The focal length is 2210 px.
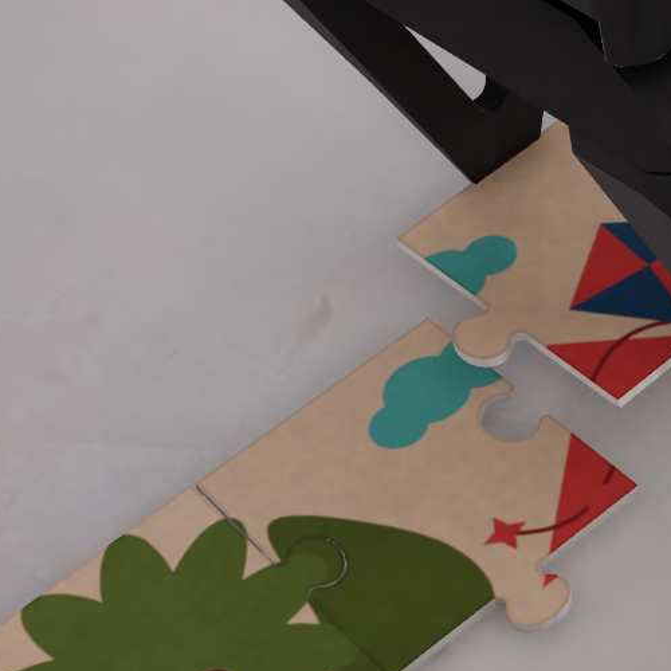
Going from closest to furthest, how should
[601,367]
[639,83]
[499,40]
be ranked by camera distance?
[639,83], [499,40], [601,367]

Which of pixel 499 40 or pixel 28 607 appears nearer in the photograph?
pixel 499 40

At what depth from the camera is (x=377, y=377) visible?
401 millimetres

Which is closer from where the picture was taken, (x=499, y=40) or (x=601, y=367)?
(x=499, y=40)

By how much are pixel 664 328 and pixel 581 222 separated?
0.100 ft

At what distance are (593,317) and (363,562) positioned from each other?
57mm

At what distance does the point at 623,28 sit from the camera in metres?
0.27

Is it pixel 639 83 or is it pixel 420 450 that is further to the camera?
pixel 420 450

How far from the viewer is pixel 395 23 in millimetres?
370

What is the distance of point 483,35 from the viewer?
30.4 cm

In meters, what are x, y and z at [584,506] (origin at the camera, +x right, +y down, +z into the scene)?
(0.042, 0.029, 0.370)

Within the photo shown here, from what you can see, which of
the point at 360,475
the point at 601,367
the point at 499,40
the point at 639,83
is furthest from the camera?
the point at 360,475

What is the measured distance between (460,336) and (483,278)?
1.4 cm

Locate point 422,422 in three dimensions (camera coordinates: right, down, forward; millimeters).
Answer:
(15, 15, 391)

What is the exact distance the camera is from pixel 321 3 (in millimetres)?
358

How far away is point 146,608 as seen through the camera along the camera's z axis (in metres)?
0.38

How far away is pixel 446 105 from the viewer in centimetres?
38.5

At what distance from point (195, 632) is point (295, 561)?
21mm

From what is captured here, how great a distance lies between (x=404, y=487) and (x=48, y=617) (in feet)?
0.21

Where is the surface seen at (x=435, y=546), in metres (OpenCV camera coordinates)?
(0.017, 0.035, 0.371)

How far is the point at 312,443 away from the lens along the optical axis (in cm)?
39.4

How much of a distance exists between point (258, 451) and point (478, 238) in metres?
0.06

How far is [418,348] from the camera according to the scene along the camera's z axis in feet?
1.32
